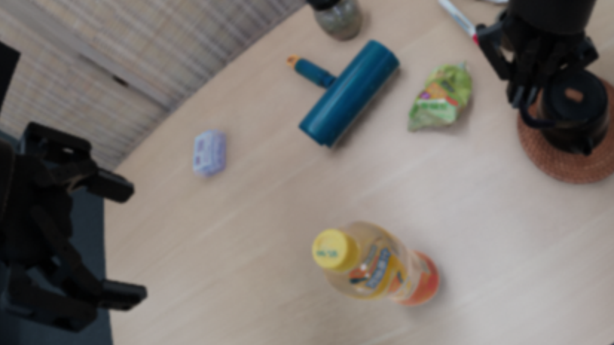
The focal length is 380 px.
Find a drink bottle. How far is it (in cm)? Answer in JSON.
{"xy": [403, 265], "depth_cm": 31.6}
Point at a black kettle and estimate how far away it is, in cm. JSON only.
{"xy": [552, 125], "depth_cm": 34.9}
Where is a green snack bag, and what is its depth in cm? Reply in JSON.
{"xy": [443, 92], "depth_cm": 48.0}
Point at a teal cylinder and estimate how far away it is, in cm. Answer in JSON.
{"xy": [336, 121], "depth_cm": 54.4}
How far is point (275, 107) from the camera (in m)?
0.686
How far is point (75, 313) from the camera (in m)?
0.176
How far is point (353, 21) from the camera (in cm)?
61.5
